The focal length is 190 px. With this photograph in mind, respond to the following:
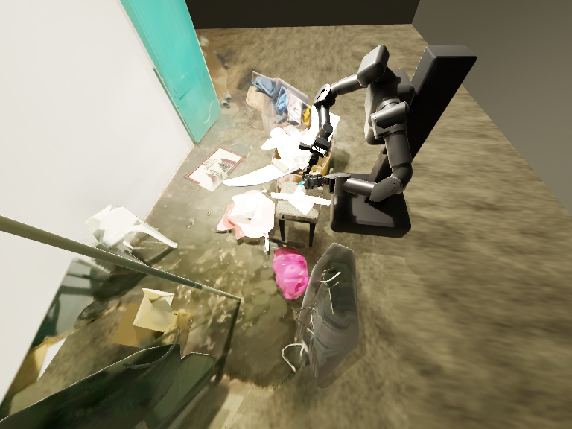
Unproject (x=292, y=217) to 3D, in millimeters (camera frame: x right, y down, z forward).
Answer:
(44, 23, 1303)

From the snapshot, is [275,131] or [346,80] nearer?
[346,80]

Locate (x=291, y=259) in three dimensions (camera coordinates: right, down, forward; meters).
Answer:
(0.044, 0.353, 1.474)

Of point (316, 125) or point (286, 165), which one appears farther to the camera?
point (316, 125)

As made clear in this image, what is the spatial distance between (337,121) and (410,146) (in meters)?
0.922

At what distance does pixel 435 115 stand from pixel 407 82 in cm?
23.4

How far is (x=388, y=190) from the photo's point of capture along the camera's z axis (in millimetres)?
816

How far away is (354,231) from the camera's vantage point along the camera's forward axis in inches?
60.81

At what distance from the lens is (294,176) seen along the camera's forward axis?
1.528 meters

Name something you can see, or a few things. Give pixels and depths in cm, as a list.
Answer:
- pink bag (293, 277): 140.1 cm
- wicker stool (287, 211): 130.5 cm
- long white curved board (250, 179): 148.8 cm
- white foam bar (303, 198): 133.6 cm

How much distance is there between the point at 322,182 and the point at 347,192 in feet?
0.489

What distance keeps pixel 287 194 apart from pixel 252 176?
356mm

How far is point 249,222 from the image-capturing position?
1.708m

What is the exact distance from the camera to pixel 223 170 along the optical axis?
2.243 metres

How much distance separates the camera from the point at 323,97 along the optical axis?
3.859 ft

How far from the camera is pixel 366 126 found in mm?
1128

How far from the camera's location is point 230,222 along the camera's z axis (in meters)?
1.760

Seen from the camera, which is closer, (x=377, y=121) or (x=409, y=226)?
(x=377, y=121)
